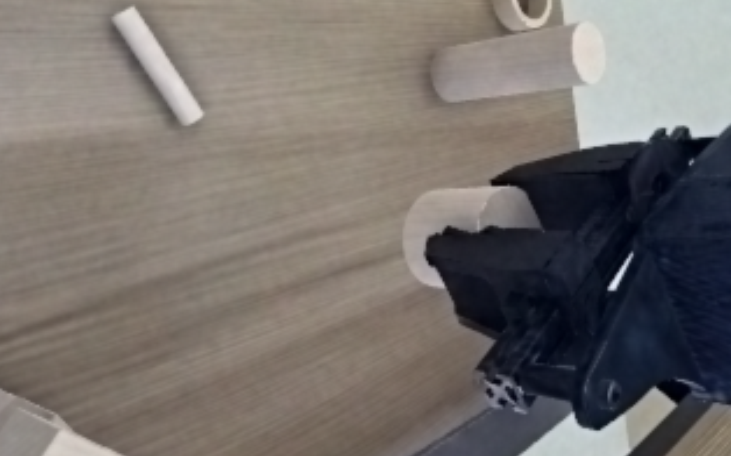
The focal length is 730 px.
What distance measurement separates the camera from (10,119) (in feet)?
0.853

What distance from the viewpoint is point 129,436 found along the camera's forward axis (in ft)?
0.961

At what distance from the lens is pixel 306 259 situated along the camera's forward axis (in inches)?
13.29

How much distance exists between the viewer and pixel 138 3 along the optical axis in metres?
0.283

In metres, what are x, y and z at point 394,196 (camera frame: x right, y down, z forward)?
(0.016, -0.018, 0.369)

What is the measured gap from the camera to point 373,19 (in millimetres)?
356

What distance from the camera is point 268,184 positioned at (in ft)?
1.061

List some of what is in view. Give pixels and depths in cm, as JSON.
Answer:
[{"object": "small thin white stick", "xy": [166, 75], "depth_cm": 28.2}, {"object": "long cylinder", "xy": [562, 54], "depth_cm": 31.7}]

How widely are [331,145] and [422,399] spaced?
0.138 m

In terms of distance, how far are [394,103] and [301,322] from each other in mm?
114

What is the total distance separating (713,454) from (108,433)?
23.7 centimetres

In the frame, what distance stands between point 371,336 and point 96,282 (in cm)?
13.1

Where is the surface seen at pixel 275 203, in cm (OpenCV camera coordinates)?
(-3.6, -1.3, 32.6)

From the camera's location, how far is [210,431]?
1.027 ft

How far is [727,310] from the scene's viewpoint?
0.148 meters
